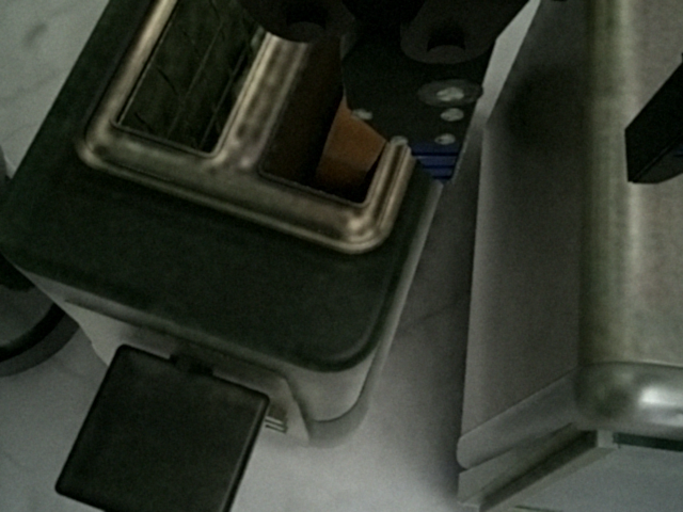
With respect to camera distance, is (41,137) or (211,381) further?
(211,381)

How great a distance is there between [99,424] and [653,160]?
7.80 inches

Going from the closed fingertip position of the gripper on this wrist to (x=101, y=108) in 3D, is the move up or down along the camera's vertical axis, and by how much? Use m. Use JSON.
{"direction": "up", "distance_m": 0.026}

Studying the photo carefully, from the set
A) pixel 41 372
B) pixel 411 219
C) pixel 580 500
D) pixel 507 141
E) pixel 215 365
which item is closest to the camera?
pixel 411 219

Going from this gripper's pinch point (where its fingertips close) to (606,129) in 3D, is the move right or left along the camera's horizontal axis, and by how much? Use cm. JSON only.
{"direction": "right", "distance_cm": 3.7}

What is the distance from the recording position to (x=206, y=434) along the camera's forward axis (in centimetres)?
26.5

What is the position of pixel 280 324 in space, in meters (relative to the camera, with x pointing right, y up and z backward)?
(-0.019, -0.021, -0.233)

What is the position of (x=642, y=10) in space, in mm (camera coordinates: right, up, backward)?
(97, 80, -248)

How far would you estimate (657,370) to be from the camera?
207mm

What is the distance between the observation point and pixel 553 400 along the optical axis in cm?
23.8

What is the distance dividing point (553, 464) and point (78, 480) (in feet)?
0.527

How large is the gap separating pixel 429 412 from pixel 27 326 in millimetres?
213

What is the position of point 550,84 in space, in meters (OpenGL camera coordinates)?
(0.083, 0.068, -0.303)

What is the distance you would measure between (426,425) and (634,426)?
0.209 metres

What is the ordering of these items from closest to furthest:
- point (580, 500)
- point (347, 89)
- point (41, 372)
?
1. point (347, 89)
2. point (580, 500)
3. point (41, 372)

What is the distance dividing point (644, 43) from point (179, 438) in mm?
202

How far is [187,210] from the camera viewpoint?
24.5cm

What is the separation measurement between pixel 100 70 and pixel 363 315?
4.82 inches

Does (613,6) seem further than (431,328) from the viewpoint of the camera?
No

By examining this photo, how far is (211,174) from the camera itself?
0.248 metres

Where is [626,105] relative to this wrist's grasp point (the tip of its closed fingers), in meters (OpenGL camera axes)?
(0.043, 0.024, -0.058)

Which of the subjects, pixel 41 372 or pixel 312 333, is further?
pixel 41 372

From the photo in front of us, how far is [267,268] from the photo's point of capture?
239 millimetres

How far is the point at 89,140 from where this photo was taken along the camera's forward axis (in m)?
0.250

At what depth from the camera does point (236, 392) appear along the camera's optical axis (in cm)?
27.1

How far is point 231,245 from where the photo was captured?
24.1 centimetres

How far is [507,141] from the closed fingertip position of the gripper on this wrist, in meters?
0.202
